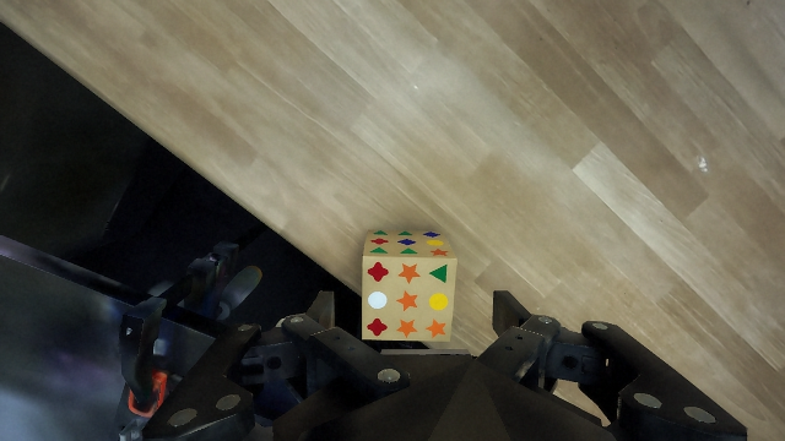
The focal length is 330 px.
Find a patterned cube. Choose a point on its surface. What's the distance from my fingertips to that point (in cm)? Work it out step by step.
Where the fingertips would meet: at (412, 300), depth ≈ 19.1 cm
Patterned cube: at (395, 270), depth ≈ 19.5 cm
Forward = object depth - fingertip depth = 19.5 - 19.1 = 0.4 cm
Right of the fingertips ≈ -1.0 cm
Down from the fingertips ≈ -1.7 cm
Straight-line distance = √(forward² + right² + down²) = √(0.4² + (-1.0)² + (-1.7)²) = 2.0 cm
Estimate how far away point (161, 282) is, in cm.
105.4
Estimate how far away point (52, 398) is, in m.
0.279
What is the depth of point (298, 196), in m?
0.241
